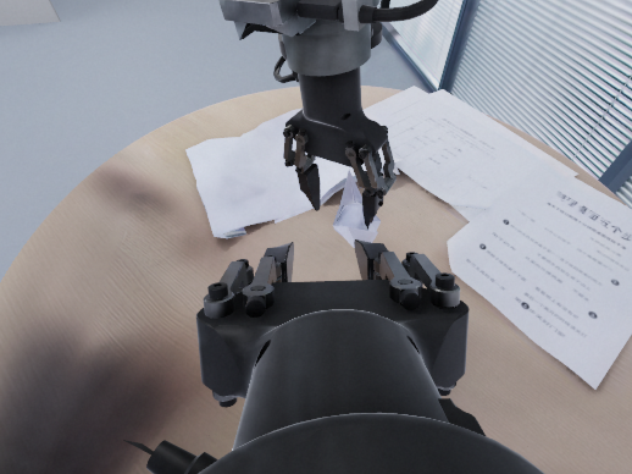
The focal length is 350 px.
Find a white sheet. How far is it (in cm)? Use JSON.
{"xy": [454, 103], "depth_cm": 68.1}
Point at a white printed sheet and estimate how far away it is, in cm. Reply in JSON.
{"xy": [416, 126], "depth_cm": 62.8}
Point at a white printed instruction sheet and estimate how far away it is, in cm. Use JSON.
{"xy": [554, 240], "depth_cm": 46.9}
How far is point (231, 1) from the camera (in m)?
0.185
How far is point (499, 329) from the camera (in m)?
0.388
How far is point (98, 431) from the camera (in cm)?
31.9
